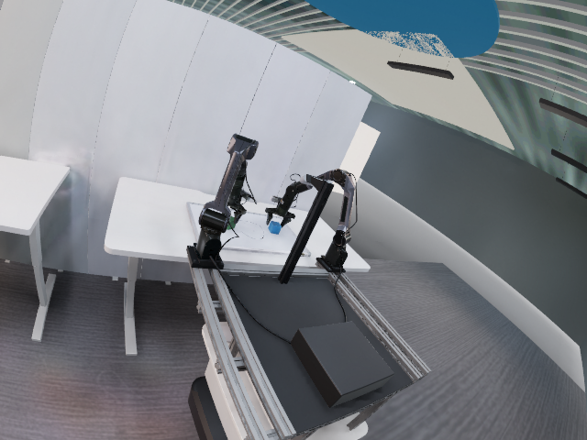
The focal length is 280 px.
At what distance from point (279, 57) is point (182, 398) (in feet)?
6.283

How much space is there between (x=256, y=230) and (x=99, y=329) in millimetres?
1086

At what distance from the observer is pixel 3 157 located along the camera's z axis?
0.911 m

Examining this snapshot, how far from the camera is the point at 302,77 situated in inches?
60.96

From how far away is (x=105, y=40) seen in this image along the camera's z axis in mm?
963

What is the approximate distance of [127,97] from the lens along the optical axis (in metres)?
1.173

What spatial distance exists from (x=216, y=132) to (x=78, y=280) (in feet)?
4.366

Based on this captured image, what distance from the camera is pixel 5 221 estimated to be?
633 millimetres

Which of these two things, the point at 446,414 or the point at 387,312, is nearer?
the point at 446,414

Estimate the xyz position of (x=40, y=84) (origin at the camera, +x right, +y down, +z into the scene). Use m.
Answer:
(-1.293, -0.692, 0.895)

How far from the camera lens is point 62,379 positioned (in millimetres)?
864

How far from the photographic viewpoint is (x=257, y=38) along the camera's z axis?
4.294ft

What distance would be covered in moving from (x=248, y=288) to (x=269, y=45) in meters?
1.284

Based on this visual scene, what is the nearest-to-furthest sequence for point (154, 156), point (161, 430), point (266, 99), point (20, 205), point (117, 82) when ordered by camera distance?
point (20, 205) → point (161, 430) → point (117, 82) → point (154, 156) → point (266, 99)

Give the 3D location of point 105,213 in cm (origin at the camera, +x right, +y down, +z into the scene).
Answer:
(-111.8, -4.1, 141.3)

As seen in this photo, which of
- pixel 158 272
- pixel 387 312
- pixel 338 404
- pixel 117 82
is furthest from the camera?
pixel 387 312

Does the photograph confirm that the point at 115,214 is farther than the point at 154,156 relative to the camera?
No

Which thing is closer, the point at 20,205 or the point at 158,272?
the point at 20,205

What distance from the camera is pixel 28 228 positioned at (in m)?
0.685

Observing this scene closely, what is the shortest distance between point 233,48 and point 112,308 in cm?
166.9

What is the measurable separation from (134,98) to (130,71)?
0.491 feet

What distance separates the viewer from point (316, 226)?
188.1 centimetres

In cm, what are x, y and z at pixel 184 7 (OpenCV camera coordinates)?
(-54.7, -106.9, 105.3)
